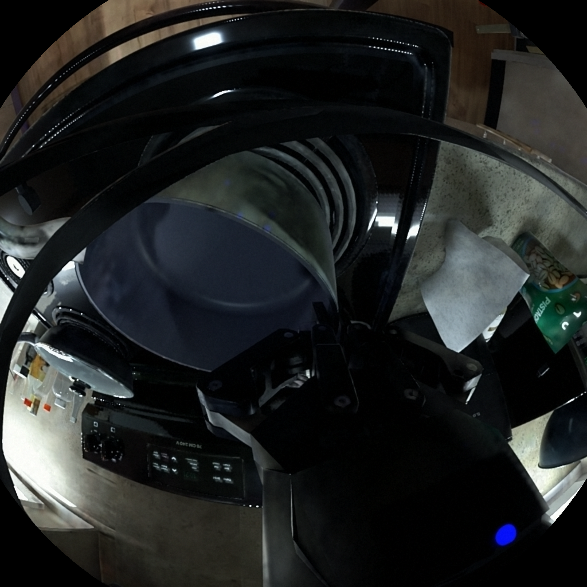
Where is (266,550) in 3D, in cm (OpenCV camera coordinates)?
(-0.6, 6.1, 3.3)

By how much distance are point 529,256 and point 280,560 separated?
1.477 feet

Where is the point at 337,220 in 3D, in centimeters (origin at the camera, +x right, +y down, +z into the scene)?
(3.8, -6.3, 19.8)

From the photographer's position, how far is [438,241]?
11.37 inches

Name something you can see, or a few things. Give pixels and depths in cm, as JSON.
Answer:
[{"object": "white wipe", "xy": [457, 313], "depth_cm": 25.8}, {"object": "frying pan", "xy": [87, 347], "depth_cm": 31.8}]

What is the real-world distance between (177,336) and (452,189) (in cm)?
35.5

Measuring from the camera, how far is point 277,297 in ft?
0.818

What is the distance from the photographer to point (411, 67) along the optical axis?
10.2 centimetres

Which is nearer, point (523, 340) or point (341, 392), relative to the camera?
point (341, 392)

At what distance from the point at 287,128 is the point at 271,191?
0.082m

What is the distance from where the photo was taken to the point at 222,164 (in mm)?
105

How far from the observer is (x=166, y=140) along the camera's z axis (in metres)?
0.143

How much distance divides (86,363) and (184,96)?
42.9cm

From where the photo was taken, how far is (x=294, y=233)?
0.103 meters

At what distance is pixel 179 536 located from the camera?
0.328 metres

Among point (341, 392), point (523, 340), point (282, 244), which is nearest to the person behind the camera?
point (341, 392)

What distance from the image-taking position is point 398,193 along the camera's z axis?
18.8 cm
